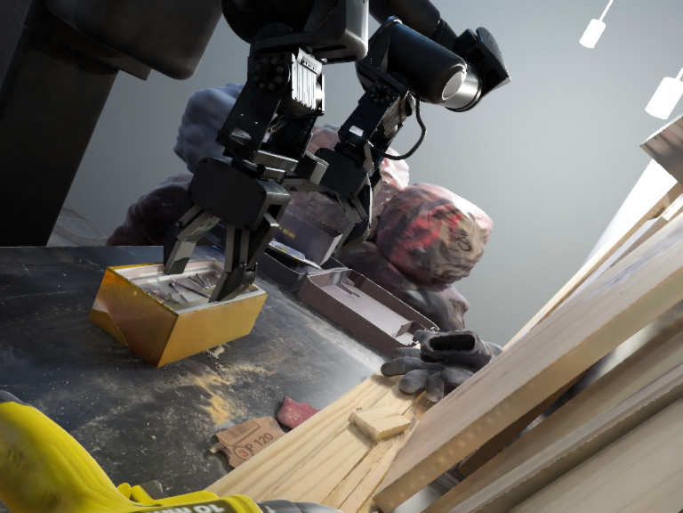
Q: What's the depth to the spot at pixel (64, 468) (inches)?
A: The range from the camera to the spot at pixel (64, 468) is 10.7 inches.
Q: The grey gloves at (449, 348) — depth (inches)?
A: The grey gloves at (449, 348) have a depth from the camera of 28.8 inches.
Q: How much more depth does the small pale wooden block at (365, 420) have than the leaning batten at (661, 394) (inches)?
A: With the leaning batten at (661, 394) set to zero depth, the small pale wooden block at (365, 420) sits at 9.6 inches.
Q: Work out how far the grey gloves at (449, 348) is from the leaning batten at (661, 394). Measure in inches.
A: The Euclidean distance from the grey gloves at (449, 348) to the leaning batten at (661, 394) measures 18.8 inches.
Q: Range to the yellow box at (161, 329) (inches)?
A: The yellow box at (161, 329) has a depth from the camera of 19.4 inches.
Q: farther from camera: the spot at pixel (349, 440) or the spot at pixel (365, 184)?
A: Measured from the camera, the farther of the spot at pixel (349, 440) and the spot at pixel (365, 184) is the spot at pixel (365, 184).
Q: What's the z-distance of the spot at pixel (112, 3) from the camera (inches)?
A: The camera's distance to the spot at pixel (112, 3) comes out to 26.7 inches.
